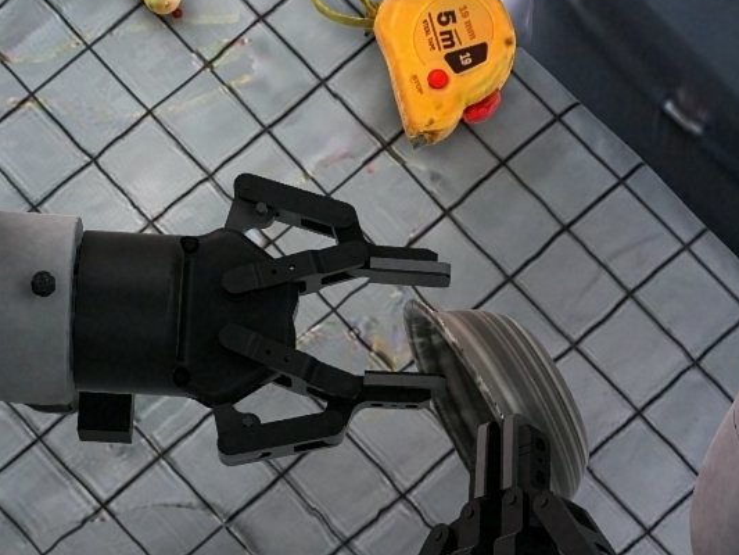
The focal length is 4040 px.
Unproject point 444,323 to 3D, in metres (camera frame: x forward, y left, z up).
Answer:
(1.830, -0.034, -0.021)

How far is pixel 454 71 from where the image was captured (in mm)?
2029

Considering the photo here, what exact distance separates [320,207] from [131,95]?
22.5 centimetres

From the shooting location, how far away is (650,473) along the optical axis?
2001 mm

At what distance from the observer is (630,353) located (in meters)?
2.02

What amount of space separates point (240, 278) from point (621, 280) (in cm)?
25.1

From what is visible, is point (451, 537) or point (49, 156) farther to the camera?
point (49, 156)

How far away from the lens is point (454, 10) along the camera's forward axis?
6.690 feet

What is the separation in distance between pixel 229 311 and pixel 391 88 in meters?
0.24

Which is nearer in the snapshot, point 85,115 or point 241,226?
point 241,226

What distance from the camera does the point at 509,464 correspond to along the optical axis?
1.78m

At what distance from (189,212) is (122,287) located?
8.25 inches

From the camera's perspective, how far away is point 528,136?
2.05m

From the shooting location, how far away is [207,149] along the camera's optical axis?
205.7 cm

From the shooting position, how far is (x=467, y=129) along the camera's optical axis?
2056mm

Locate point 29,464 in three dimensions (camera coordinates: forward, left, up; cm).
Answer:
(201.0, 16.9, -9.3)

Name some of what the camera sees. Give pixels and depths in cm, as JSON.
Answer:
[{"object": "yellow tape measure", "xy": [467, 61], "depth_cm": 203.1}]
